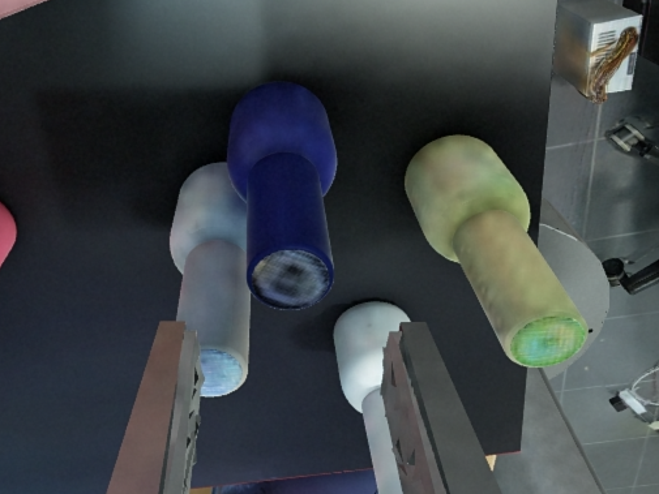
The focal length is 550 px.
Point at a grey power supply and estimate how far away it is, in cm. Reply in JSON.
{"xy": [585, 56], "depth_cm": 106.5}
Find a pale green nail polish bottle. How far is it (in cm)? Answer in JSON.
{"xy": [466, 177], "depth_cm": 15.9}
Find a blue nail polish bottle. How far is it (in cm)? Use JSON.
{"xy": [304, 134], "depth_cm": 14.6}
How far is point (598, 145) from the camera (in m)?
1.321
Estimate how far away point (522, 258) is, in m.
0.135
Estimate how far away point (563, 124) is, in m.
1.292
